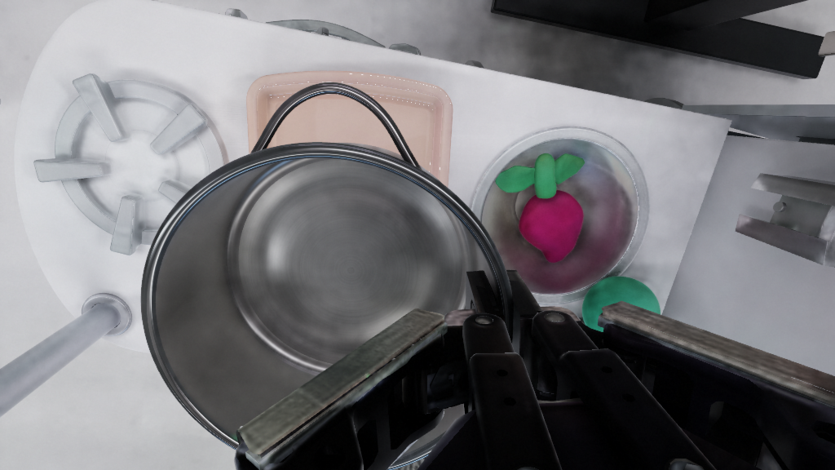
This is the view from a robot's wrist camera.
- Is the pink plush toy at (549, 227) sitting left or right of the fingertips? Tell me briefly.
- The pink plush toy at (549, 227)? right.
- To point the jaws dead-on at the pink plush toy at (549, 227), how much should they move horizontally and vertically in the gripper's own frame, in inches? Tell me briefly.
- It's 4.0 inches to the right and 1.9 inches down.
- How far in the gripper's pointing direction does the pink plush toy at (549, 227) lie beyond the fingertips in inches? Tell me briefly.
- Approximately 9.3 inches.
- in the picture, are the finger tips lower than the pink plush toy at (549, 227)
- Yes.
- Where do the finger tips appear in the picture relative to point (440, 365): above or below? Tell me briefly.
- The finger tips appear above point (440, 365) in the picture.
